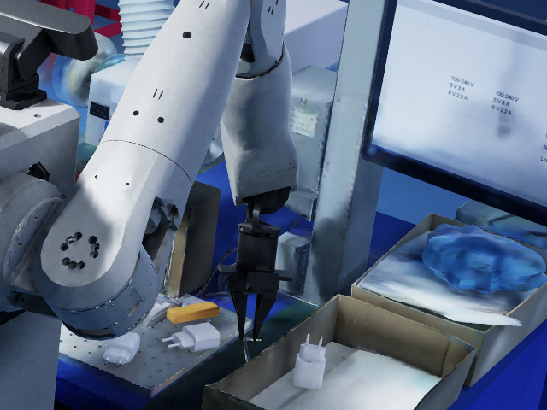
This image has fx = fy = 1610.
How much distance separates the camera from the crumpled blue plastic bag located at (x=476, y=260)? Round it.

8 feet

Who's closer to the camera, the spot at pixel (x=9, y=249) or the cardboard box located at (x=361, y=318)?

the spot at pixel (x=9, y=249)

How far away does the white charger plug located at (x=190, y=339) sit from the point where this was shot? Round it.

8 feet

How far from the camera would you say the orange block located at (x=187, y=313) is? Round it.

8 feet

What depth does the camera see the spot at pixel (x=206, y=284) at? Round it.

8 feet

